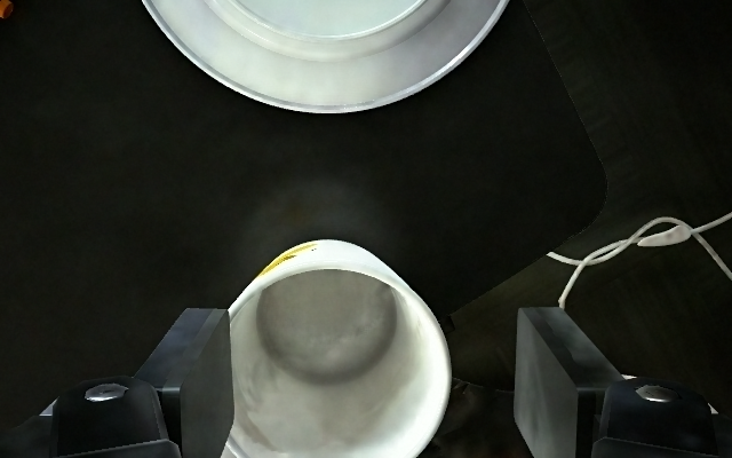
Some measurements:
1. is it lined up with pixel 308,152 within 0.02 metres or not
no
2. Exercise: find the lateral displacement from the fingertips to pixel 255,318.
Laterally, pixel 255,318 lies away from the gripper tips by 0.055 metres left.
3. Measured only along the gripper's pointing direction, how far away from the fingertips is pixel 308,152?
Measured along the approach axis, the fingertips are short of pixel 308,152 by 0.224 metres.
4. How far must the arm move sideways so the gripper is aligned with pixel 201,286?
Measured sideways from the fingers, the position of pixel 201,286 is 0.083 metres left.
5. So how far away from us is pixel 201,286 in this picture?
The camera sees pixel 201,286 at a depth of 0.362 metres.
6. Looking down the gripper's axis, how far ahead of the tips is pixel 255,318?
Looking down the gripper's axis, the fingertips are behind pixel 255,318 by 0.209 metres.
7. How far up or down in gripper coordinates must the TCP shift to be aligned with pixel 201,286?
The up/down move of the end effector in its own frame that lines it up with pixel 201,286 is 0.046 metres down.
